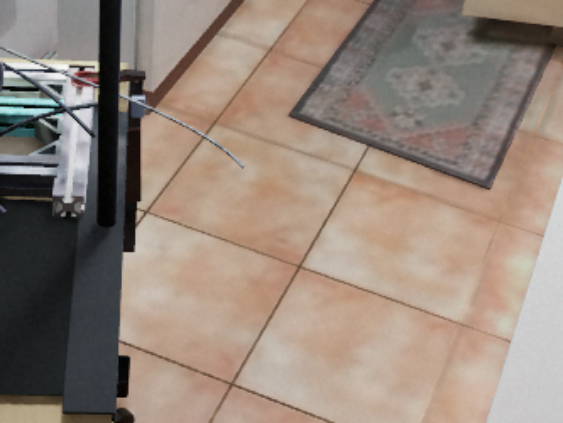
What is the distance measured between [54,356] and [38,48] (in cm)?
125.5

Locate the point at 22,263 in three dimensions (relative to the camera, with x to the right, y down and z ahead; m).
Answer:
(-0.306, 0.061, 1.444)

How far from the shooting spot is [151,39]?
8.988 ft

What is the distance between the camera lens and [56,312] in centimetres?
139.0

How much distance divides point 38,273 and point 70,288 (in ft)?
0.149

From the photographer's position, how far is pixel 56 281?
142.7 cm

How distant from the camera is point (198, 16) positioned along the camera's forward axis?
116.59 inches

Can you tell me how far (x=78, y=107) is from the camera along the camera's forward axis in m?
1.429

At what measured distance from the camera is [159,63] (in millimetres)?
2812

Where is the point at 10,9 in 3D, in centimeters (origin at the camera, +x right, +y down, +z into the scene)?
(-51.3, -38.3, 230.8)

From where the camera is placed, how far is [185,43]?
2.932 meters

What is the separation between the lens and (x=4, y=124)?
1622 millimetres

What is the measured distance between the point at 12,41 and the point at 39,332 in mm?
1126

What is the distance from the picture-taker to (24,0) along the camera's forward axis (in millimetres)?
2347

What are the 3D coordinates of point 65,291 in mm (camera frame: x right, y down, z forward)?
(-251, 93, 1416)
